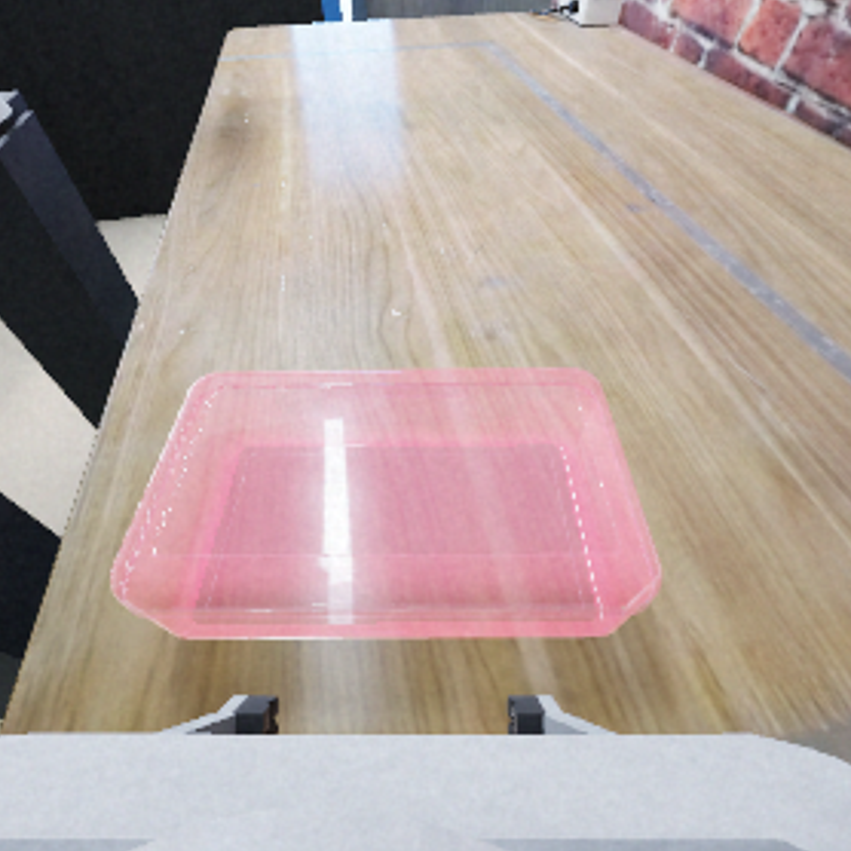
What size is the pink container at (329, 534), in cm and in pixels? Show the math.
Physical size: about 19.7 cm
Edges: (138, 506), (639, 500)
Size in pixels = sqrt((639 - 138)^2 + (506 - 500)^2) = 501 px
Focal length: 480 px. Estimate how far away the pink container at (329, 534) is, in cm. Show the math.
Depth = focal length * physical size / size in pixels = 480 * 19.7 / 501 = 18.9 cm
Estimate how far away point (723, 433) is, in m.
0.281
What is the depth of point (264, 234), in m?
0.433
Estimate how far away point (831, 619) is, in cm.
21.3
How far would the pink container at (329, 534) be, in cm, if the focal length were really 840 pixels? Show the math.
Depth = focal length * physical size / size in pixels = 840 * 19.7 / 501 = 33.0 cm
